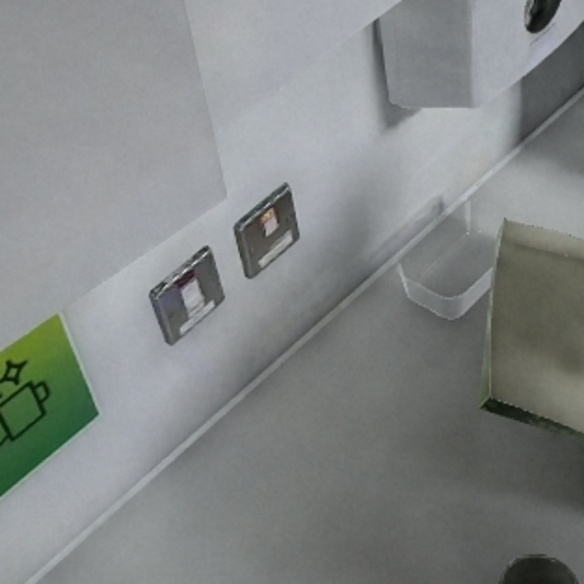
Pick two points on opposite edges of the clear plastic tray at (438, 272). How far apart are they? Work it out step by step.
Physical size ≈ 18.0 cm
Opposite edges: (413, 300), (507, 206)
Size in the image = √((507 - 413)² + (300 - 206)²) = 133 px
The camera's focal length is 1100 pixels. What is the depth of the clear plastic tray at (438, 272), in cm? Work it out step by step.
Depth = focal length · physical size / size in the image = 1100 · 18.0 / 133 = 148.9 cm
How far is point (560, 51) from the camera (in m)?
1.565
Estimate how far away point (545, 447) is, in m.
1.211
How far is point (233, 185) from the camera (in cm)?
116.4
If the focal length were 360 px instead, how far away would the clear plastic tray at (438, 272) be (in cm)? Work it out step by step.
Depth = focal length · physical size / size in the image = 360 · 18.0 / 133 = 48.7 cm
